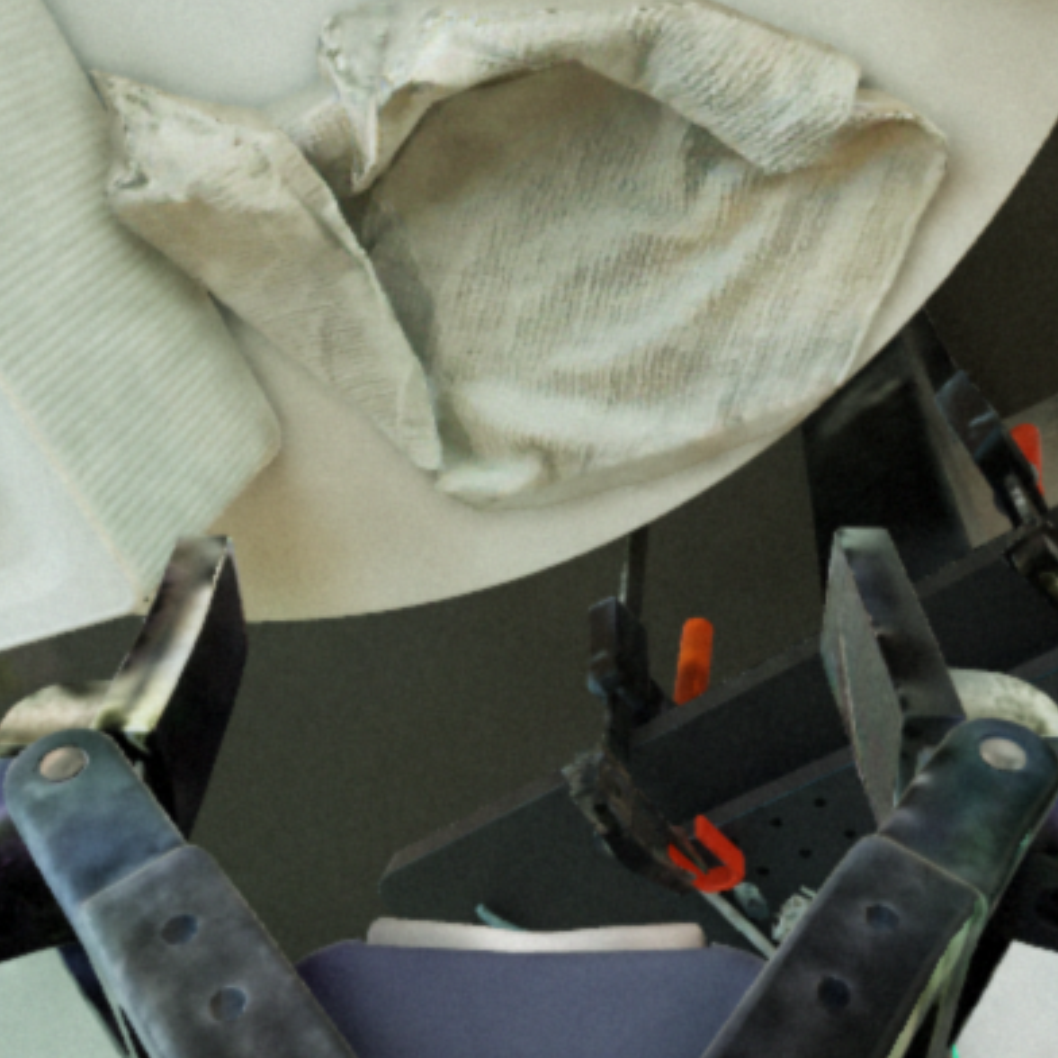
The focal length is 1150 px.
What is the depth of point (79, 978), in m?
0.125
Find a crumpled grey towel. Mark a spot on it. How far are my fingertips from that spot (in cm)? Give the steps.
Where the fingertips would meet: at (531, 538), depth ≈ 17.7 cm
Crumpled grey towel: at (611, 203), depth ≈ 55.2 cm
Forward = object depth − fingertip depth = 55.2 − 17.7 = 37.5 cm
Right of the fingertips ≈ 3.7 cm
Down from the fingertips ≈ -11.9 cm
Distance = √(forward² + right² + down²) = √(37.5² + 3.7² + (-11.9)²) = 39.5 cm
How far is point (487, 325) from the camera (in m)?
0.591
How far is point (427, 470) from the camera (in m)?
0.654
